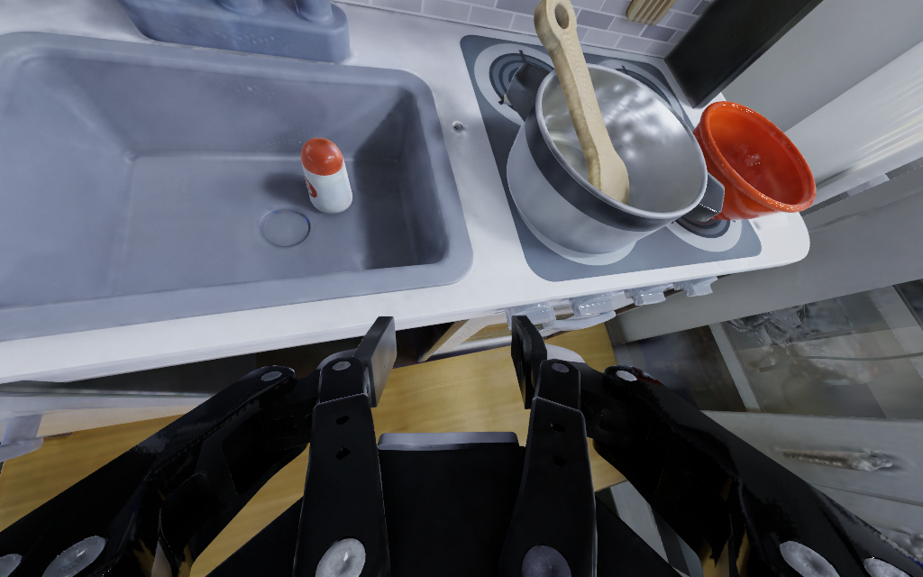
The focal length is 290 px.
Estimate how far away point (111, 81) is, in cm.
18.7
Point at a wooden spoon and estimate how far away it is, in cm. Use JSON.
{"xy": [580, 105], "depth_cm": 18.9}
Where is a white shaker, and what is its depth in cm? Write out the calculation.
Position in the image: (321, 181)
Edges: (316, 137), (335, 213)
Size in the image = sqrt((335 - 316)^2 + (213 - 137)^2) = 78 px
Actual size: about 6.1 cm
Distance = focal length * actual size / size in the image = 290 * 6.1 / 78 = 22.7 cm
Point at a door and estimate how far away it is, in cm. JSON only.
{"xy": [32, 417], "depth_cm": 20.6}
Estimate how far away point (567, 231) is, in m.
0.19
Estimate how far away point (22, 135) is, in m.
0.16
